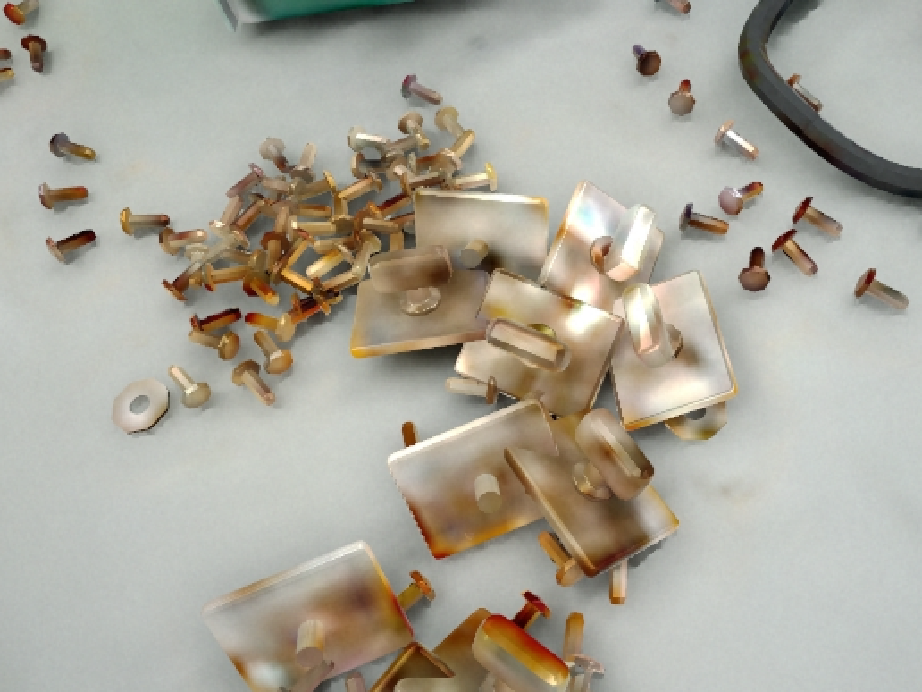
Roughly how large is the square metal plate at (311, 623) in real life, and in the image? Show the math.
True size ≈ 2.5 cm
Edges: (228, 656), (391, 589)
Apparent size = √((391 - 228)² + (656 - 589)²) = 176 px
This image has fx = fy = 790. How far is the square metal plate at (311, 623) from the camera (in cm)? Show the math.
Distance from the camera = focal length × true size / apparent size = 790 × 2.5 / 176 = 11.2 cm
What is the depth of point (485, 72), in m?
0.181
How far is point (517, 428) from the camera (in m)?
0.120
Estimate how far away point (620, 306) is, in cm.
14.0
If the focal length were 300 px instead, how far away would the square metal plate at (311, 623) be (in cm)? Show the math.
Distance from the camera = focal length × true size / apparent size = 300 × 2.5 / 176 = 4.3 cm
